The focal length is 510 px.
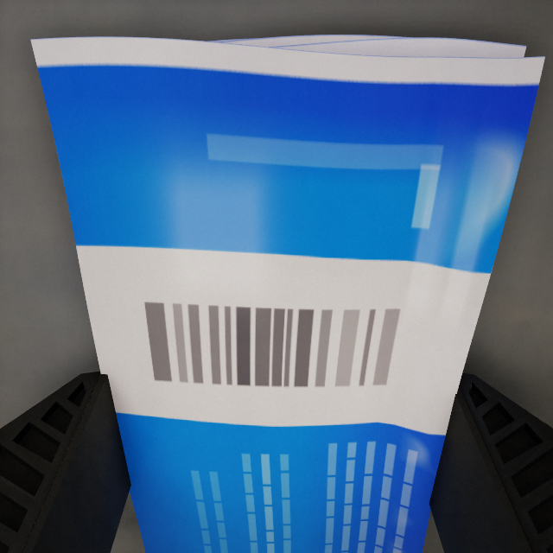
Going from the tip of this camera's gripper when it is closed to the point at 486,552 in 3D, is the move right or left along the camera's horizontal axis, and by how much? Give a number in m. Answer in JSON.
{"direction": "right", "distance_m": 0.028}

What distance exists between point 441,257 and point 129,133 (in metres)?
0.04

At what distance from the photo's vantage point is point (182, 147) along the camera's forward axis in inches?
2.45

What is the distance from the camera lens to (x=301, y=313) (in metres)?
0.07

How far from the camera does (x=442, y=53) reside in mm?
75

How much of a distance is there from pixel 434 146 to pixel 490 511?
0.156 feet

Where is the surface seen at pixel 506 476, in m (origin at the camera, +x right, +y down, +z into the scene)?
(0.030, 0.026, 0.066)

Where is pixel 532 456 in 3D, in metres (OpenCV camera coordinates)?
(0.034, 0.024, 0.069)

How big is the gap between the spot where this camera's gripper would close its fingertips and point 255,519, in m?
0.02

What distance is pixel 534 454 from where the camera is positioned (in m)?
0.07

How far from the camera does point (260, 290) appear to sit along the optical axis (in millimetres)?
72

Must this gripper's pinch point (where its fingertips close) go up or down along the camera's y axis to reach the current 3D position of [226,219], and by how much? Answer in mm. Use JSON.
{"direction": "up", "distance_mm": 33}

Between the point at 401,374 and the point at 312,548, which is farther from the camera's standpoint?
the point at 312,548

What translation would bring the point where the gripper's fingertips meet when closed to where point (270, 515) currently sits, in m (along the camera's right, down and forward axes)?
(-0.001, 0.021, 0.005)

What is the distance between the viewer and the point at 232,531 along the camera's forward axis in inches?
3.99

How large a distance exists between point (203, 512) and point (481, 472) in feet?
0.18

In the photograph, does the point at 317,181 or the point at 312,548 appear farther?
the point at 312,548

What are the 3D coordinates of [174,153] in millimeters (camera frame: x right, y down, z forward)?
(-13, -15, 63)

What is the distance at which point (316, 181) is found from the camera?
64mm

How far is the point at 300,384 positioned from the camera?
81 mm

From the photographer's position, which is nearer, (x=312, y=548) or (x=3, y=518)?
(x=3, y=518)

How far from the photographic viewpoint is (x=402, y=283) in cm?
7.2

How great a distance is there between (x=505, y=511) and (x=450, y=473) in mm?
19

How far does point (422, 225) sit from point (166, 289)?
36 millimetres
